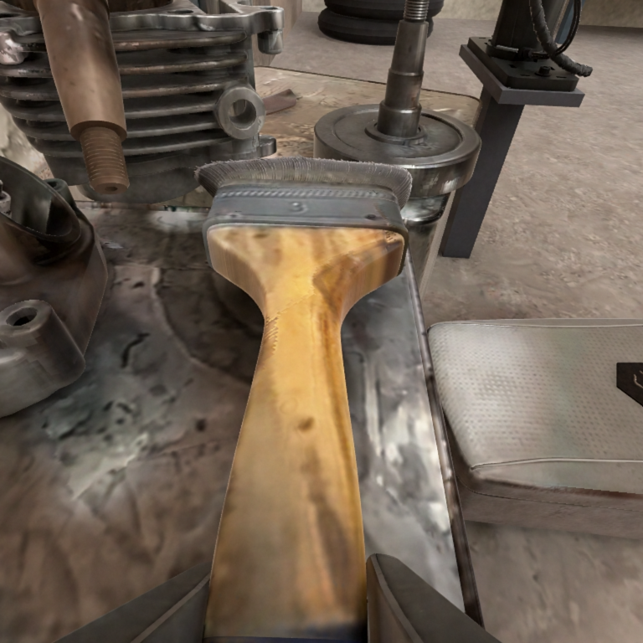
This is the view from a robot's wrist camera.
Along the camera's viewing axis, the brown sandpaper at (284, 99) is 13.2 inches out.
A straight line from the yellow handled paint brush at (331, 238) to the brown sandpaper at (284, 99) would be 10.8 inches long.
The distance between the camera and point (153, 160) comes out to 7.6 inches.
Between point (159, 53) and the yellow handled paint brush at (331, 238), the object deeper in the scene is point (159, 53).
Point (35, 429) lies at roughly 4.7 inches from the camera.
The camera is separated from point (624, 167) by 35.1 inches.
Point (519, 80) appears at a camera distance of 15.1 inches.
Point (201, 124) lies at roughly 6.9 inches from the camera.
